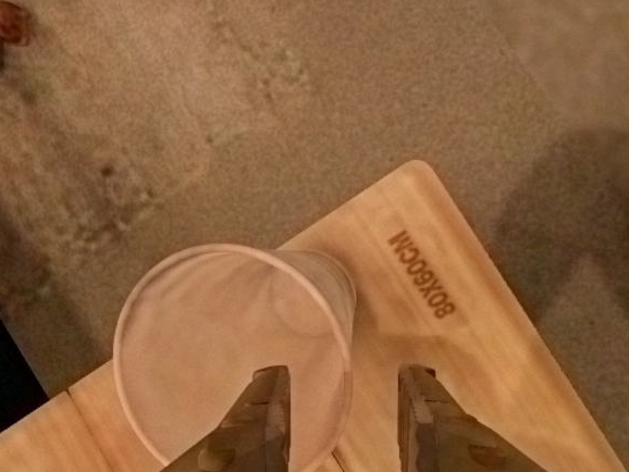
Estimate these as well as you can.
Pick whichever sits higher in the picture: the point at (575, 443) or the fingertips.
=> In the picture, the fingertips appear higher than the point at (575, 443).
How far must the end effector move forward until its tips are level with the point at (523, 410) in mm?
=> Approximately 87 mm.
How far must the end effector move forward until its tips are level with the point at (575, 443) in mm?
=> Approximately 82 mm.
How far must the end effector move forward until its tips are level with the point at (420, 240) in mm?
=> Approximately 100 mm.
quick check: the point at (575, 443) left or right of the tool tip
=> Right, I think.
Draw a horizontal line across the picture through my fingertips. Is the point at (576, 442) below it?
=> Yes.
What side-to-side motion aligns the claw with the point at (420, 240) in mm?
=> Roughly 46 mm to the right for the point at (420, 240).
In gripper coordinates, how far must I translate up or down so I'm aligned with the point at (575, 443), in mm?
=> The gripper's vertical error to the point at (575, 443), expressed in its own frame, is 73 mm down.
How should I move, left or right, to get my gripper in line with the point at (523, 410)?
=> That's right.
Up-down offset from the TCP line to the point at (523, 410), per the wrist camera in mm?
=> Move 57 mm down.
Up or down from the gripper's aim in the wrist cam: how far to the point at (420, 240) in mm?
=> Around 38 mm up, I think.
